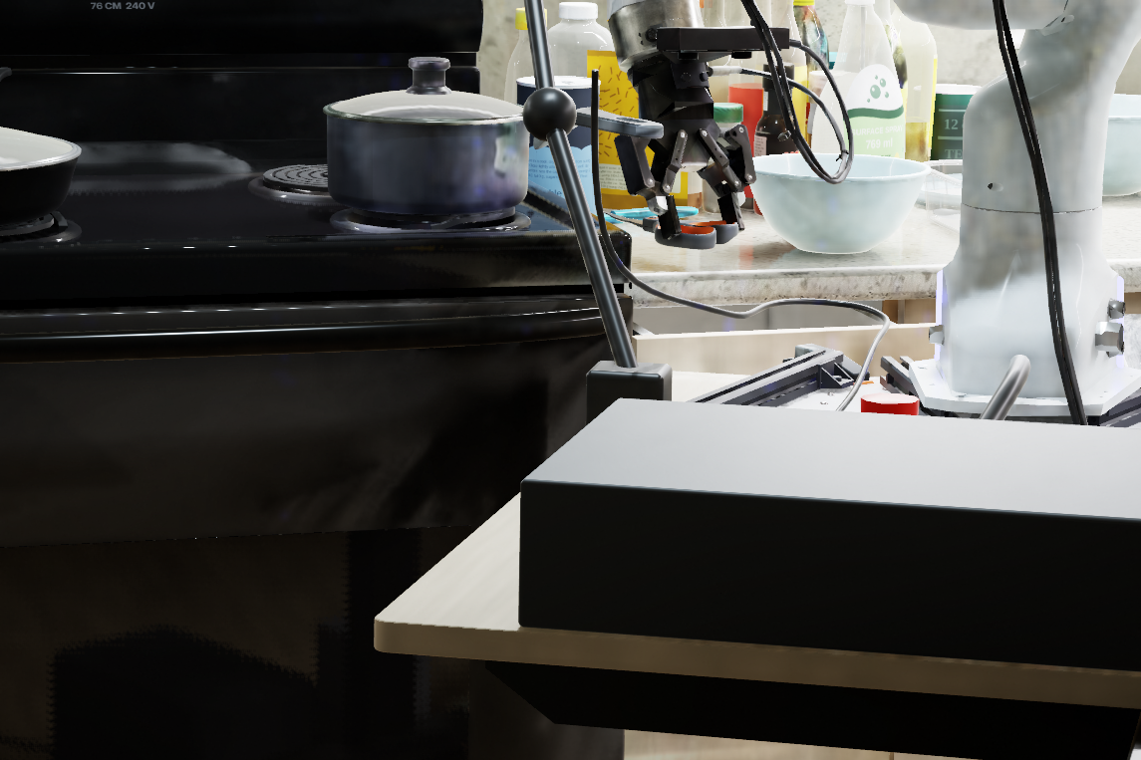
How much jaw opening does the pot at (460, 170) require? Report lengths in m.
The real width of the pot at (460, 170) is roughly 0.08m.

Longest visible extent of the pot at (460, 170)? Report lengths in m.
The object referred to as the pot at (460, 170) is roughly 0.18m long.

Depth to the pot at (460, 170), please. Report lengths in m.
The z-distance from the camera to the pot at (460, 170) is 3.03m.

